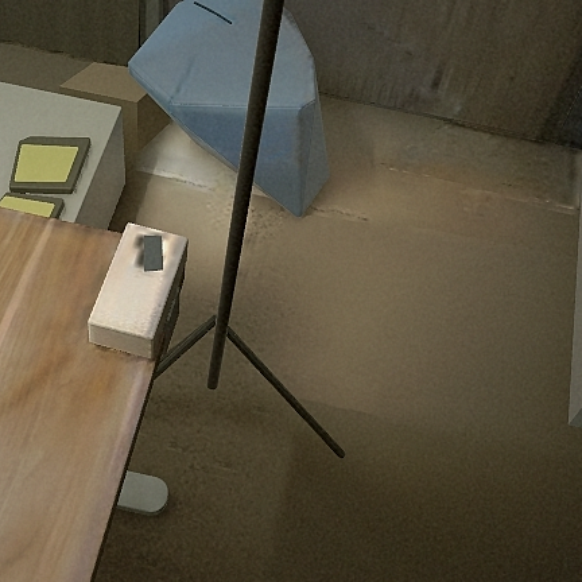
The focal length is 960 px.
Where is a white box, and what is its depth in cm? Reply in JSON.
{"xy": [135, 310], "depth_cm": 100.8}
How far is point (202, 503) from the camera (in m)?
1.852
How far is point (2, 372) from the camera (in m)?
1.018
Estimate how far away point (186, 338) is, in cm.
173.0
